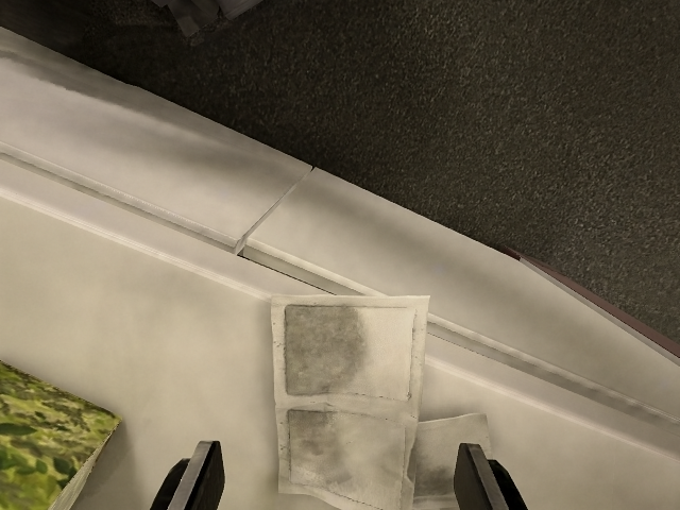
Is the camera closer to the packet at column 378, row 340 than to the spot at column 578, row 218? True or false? True.
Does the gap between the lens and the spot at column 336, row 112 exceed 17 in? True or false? True.
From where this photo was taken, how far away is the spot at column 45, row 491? 0.153 m.
